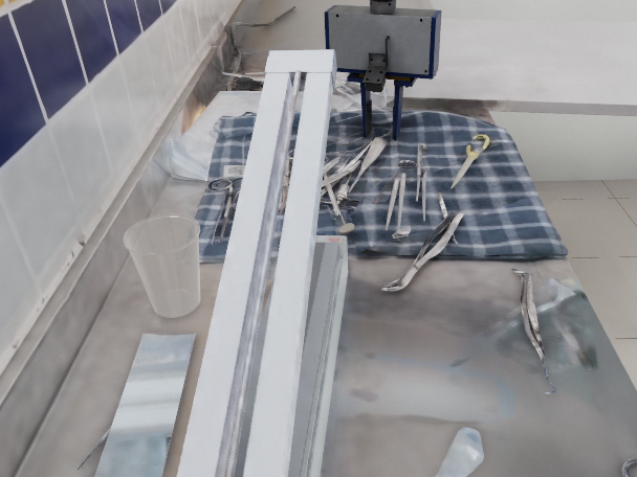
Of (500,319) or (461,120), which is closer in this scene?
(500,319)

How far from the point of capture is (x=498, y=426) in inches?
19.12

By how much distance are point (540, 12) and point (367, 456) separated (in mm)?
2208

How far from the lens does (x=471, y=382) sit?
1.724ft

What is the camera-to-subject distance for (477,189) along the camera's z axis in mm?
799

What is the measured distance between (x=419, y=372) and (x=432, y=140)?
0.487m

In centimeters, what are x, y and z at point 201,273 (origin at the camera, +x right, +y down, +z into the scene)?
(-12.7, 3.8, 67.9)

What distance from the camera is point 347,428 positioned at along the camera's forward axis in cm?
49.3

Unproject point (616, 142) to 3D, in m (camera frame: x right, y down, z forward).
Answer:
(1.257, -0.404, 2.536)

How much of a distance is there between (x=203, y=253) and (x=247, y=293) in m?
0.338

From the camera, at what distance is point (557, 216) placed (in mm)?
2406

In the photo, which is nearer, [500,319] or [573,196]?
[500,319]

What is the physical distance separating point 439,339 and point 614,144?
2.327 m

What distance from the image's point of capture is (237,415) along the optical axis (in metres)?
0.334

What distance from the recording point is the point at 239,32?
1463 millimetres

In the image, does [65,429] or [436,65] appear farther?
[436,65]

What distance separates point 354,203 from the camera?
2.546ft
